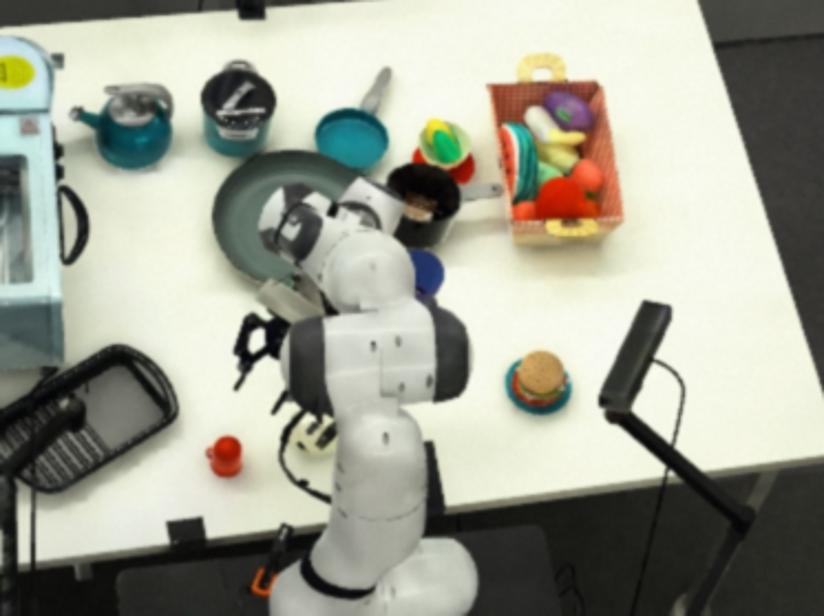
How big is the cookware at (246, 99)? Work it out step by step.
Actual size ≈ 11.1 cm
Edges: (201, 99), (276, 99)
Size in pixels = 276 − 201 = 75 px
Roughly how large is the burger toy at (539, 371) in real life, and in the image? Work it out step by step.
Actual size ≈ 8.2 cm
Edges: (539, 351), (539, 406)
Size in pixels = 406 − 351 = 55 px
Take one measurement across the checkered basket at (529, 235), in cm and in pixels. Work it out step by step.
Actual size ≈ 31.0 cm
Edges: (538, 53), (571, 244)
Size in pixels = √((571 − 538)² + (244 − 53)²) = 194 px
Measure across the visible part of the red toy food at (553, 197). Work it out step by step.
Actual size ≈ 7.5 cm
Edges: (535, 199), (585, 196)
Size in pixels = √((585 − 535)² + (199 − 196)²) = 50 px
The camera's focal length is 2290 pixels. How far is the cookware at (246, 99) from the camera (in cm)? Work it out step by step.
Distance = focal length × actual size ÷ size in pixels = 2290 × 11.1 ÷ 75 = 338.9 cm
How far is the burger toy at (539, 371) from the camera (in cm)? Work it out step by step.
Distance = focal length × actual size ÷ size in pixels = 2290 × 8.2 ÷ 55 = 341.4 cm
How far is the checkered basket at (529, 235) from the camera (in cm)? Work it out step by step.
Distance = focal length × actual size ÷ size in pixels = 2290 × 31.0 ÷ 194 = 365.9 cm
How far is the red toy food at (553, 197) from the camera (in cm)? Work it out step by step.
Distance = focal length × actual size ÷ size in pixels = 2290 × 7.5 ÷ 50 = 343.5 cm
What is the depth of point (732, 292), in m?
3.522
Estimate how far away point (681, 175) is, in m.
3.622
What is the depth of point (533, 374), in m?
3.312
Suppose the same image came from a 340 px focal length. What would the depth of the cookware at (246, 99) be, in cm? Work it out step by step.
Distance = focal length × actual size ÷ size in pixels = 340 × 11.1 ÷ 75 = 50.3 cm
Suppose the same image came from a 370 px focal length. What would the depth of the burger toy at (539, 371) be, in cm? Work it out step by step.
Distance = focal length × actual size ÷ size in pixels = 370 × 8.2 ÷ 55 = 55.2 cm
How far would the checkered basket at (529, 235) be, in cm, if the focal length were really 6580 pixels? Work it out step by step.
Distance = focal length × actual size ÷ size in pixels = 6580 × 31.0 ÷ 194 = 1051.4 cm
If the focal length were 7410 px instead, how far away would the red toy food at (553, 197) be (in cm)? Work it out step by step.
Distance = focal length × actual size ÷ size in pixels = 7410 × 7.5 ÷ 50 = 1111.5 cm
